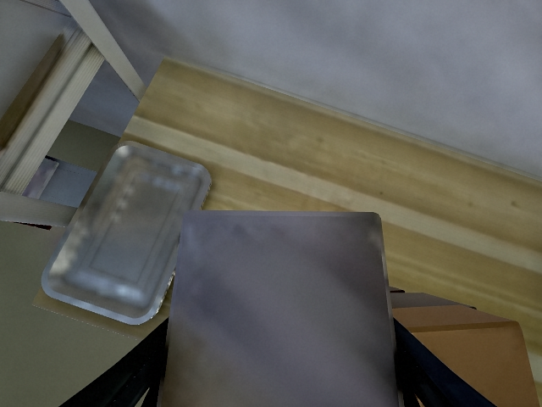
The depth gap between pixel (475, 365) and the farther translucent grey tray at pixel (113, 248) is 25.9 cm.
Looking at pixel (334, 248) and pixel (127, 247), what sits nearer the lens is pixel (334, 248).
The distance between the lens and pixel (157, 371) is 6.8 cm.
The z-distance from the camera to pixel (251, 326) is 6.8 cm.
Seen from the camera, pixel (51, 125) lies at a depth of 32.7 cm.
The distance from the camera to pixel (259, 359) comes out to 6.5 cm.
